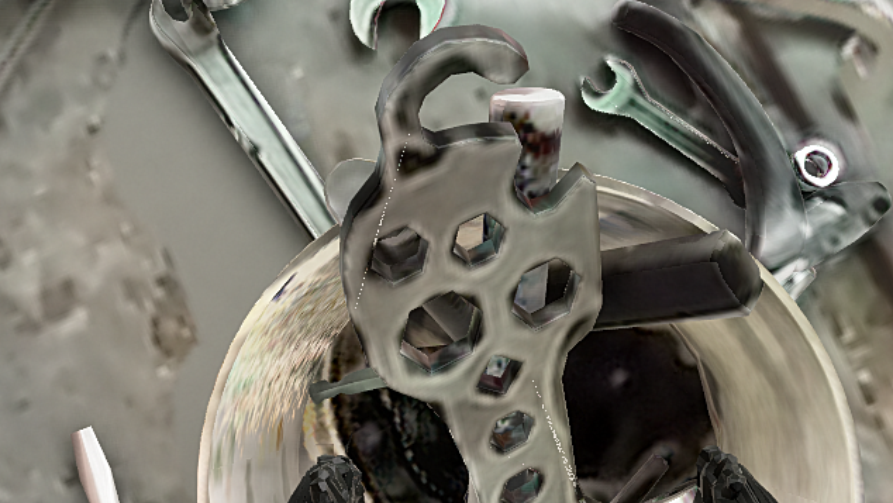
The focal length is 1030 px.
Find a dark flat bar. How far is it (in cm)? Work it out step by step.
Position in the image: (672, 274)
Edge pixels: (671, 238), (679, 322)
Size in the image = sqrt((679 - 671)^2 + (322 - 238)^2) = 84 px
Actual size ≈ 1.6 cm
Depth = focal length * actual size / size in the image = 1030 * 1.6 / 84 = 19.6 cm
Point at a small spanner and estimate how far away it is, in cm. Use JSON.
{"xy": [655, 114], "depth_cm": 34.0}
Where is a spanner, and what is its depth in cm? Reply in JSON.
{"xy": [192, 45], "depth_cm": 33.7}
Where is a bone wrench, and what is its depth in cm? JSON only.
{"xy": [426, 162], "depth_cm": 16.4}
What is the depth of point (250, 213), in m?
0.34
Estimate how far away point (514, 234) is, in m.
0.18
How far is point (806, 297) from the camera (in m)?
0.34
